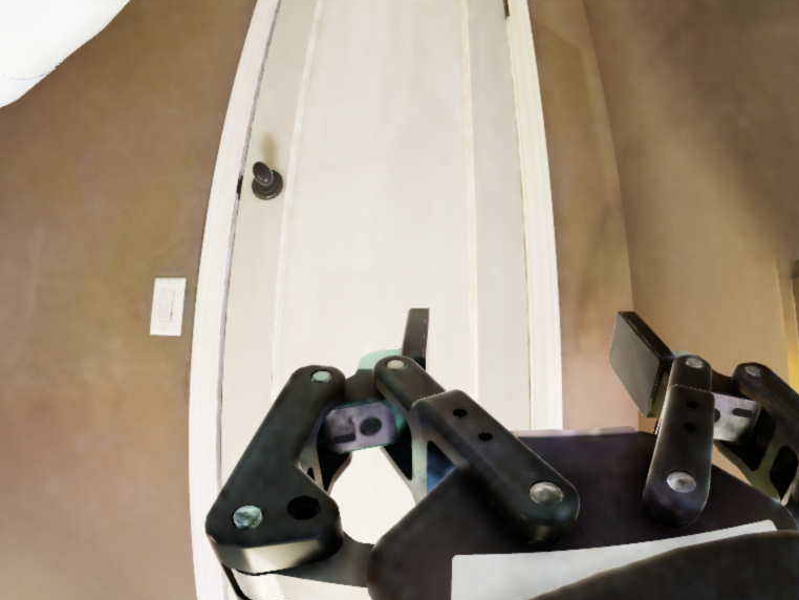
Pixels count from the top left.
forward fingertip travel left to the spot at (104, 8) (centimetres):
10.7
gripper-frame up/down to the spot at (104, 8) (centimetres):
up 16.4
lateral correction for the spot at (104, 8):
left
